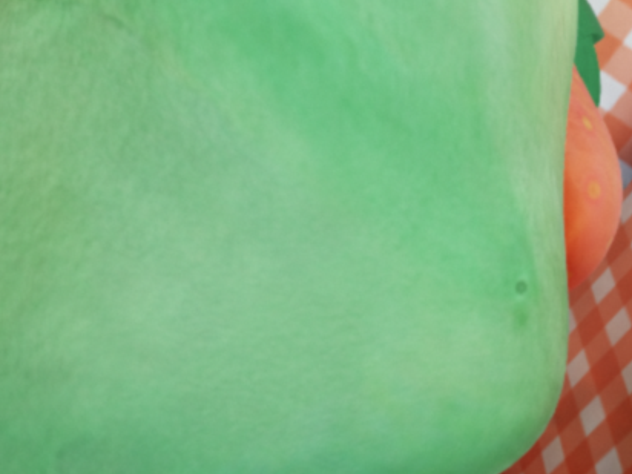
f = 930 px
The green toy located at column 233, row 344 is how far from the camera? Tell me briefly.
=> Around 0.076 m.
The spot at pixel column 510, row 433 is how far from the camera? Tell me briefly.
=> Around 0.086 m.
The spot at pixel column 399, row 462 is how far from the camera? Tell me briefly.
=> Around 0.082 m.
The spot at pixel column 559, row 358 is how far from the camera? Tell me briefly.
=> Around 0.088 m.
